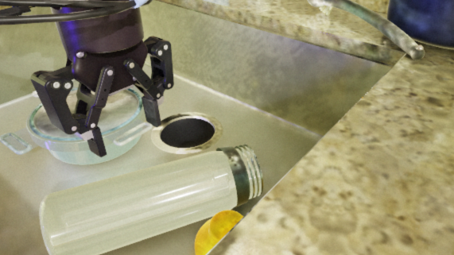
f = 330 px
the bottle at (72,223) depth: 28.1 centimetres.
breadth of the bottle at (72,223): 6.5 centimetres.
